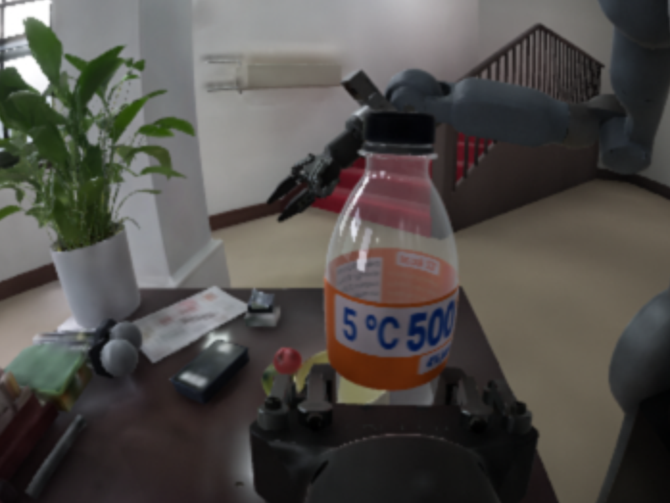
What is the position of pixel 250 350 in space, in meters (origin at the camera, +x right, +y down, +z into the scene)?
(-0.129, 0.147, 0.566)

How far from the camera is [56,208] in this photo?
21.81 inches

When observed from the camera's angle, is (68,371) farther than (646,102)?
Yes

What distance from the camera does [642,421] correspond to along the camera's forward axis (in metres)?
0.215

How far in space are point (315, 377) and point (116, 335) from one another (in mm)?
500

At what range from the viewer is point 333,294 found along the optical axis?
0.550ft

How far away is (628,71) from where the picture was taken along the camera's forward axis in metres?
0.328

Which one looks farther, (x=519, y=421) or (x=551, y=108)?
(x=551, y=108)

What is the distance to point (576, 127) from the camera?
486 millimetres

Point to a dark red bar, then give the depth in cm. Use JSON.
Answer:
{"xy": [2, 450], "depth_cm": 32.6}

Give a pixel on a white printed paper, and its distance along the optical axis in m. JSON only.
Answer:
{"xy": [185, 313], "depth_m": 0.673}

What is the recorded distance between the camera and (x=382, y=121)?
0.145 meters

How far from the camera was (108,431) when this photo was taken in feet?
1.330

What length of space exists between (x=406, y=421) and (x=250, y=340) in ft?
1.656

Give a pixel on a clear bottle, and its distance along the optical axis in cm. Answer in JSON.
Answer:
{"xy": [386, 287], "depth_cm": 15.1}

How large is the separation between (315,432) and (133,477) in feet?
1.229

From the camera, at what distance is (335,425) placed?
115 millimetres

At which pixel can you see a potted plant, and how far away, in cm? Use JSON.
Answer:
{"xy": [98, 287], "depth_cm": 61.2}

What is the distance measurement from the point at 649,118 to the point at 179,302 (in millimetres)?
839

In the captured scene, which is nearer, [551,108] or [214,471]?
[214,471]

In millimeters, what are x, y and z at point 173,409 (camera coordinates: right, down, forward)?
(-213, 200, 447)
